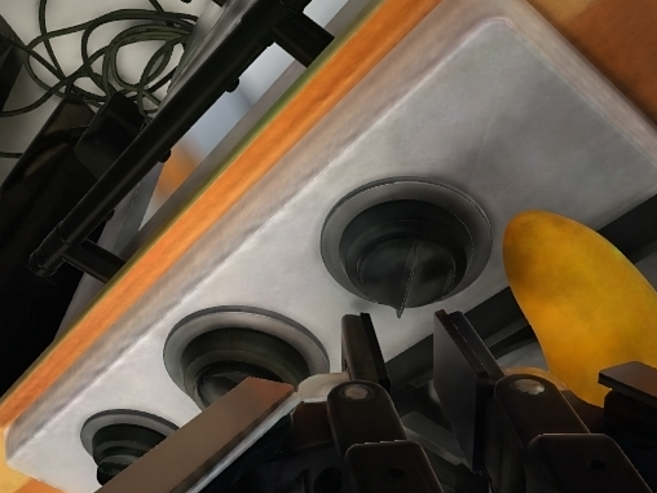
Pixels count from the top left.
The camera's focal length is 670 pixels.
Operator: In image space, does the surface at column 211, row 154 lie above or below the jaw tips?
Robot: Above.
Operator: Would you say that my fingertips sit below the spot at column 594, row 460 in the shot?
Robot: No.
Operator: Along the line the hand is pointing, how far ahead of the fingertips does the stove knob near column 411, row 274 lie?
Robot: Approximately 11 millimeters.
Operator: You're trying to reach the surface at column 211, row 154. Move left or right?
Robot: Left.
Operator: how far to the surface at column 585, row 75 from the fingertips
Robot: Approximately 81 millimeters.
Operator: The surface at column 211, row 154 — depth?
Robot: Approximately 331 millimeters.
